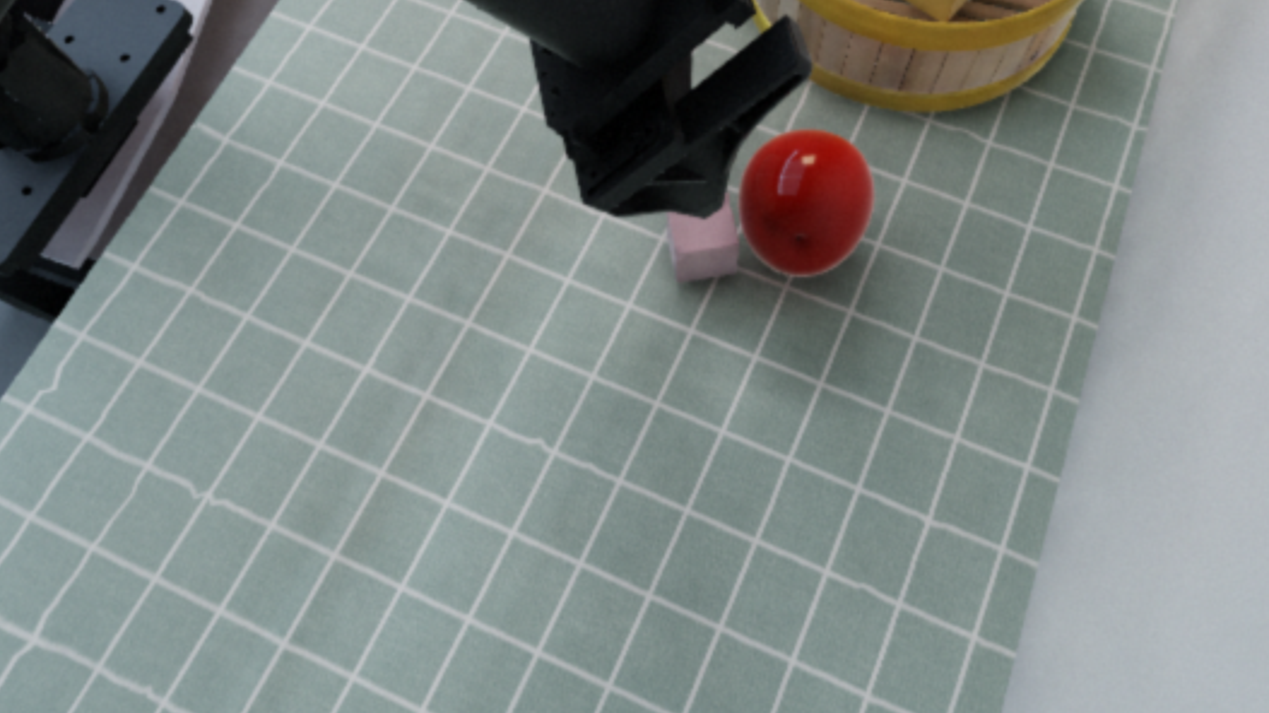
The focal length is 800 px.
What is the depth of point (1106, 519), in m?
0.351
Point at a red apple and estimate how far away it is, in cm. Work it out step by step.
Pixel: (793, 220)
Edge pixels: (806, 130), (806, 277)
Span in pixels = 277 − 130 = 147 px
Physical span ≈ 7.4 cm
Depth = focal length × physical span ÷ span in pixels = 800 × 7.4 ÷ 147 = 40.3 cm
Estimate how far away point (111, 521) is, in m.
0.415
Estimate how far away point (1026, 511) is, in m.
0.416
